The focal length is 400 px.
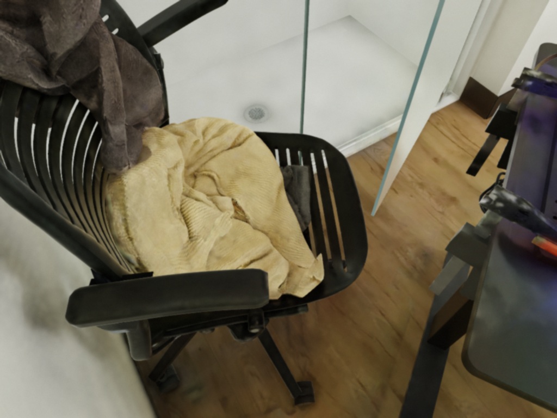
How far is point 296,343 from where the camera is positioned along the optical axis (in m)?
1.149

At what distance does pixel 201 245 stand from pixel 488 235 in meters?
0.431

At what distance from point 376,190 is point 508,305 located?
1.029 meters

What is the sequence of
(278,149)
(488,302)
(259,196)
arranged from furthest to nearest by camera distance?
(278,149) > (259,196) > (488,302)

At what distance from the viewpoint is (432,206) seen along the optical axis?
4.608 ft

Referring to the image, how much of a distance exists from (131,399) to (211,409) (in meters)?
0.300

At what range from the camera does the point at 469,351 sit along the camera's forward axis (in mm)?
412

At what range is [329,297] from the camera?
1224 mm

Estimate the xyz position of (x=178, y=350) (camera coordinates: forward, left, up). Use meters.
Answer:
(1.019, 0.253, -0.356)

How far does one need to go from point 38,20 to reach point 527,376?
684 millimetres

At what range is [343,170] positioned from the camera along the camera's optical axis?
86.6 cm

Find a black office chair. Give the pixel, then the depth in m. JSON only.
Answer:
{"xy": [180, 313], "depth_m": 0.470}

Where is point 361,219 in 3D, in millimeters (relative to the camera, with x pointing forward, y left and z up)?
(795, -163, -21)

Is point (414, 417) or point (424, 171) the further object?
point (424, 171)

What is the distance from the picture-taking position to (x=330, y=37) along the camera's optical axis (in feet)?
6.419

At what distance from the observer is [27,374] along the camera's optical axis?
0.450 meters

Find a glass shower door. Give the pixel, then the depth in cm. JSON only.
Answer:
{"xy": [442, 42], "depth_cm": 97.4}

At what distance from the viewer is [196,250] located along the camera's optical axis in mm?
684

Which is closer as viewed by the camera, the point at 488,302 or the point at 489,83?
the point at 488,302
